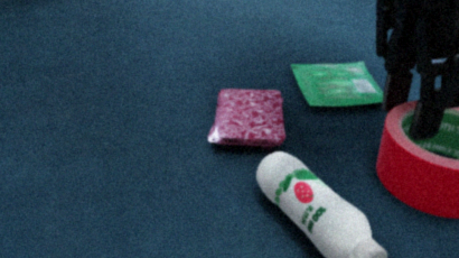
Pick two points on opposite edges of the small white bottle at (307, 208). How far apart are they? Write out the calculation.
Physical span ≈ 3.4 cm
Opposite edges: (295, 224), (327, 186)
Apparent span = sqrt((327 - 295)^2 + (224 - 186)^2) = 50 px
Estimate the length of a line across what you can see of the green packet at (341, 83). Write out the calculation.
Physical span ≈ 8.8 cm
Opposite edges: (298, 86), (376, 82)
Apparent span = sqrt((376 - 298)^2 + (86 - 82)^2) = 78 px
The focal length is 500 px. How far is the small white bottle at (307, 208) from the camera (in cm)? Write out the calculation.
Distance from the camera = focal length * physical span / apparent span = 500 * 3.4 / 50 = 34.0 cm
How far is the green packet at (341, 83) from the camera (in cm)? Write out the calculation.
Distance from the camera = focal length * physical span / apparent span = 500 * 8.8 / 78 = 56.4 cm
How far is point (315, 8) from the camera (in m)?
0.755
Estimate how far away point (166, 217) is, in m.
0.366
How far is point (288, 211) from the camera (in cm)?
35.2
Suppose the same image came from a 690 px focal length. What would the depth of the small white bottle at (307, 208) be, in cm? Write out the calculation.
Distance from the camera = focal length * physical span / apparent span = 690 * 3.4 / 50 = 46.9 cm
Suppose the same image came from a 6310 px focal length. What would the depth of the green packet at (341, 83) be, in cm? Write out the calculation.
Distance from the camera = focal length * physical span / apparent span = 6310 * 8.8 / 78 = 711.9 cm
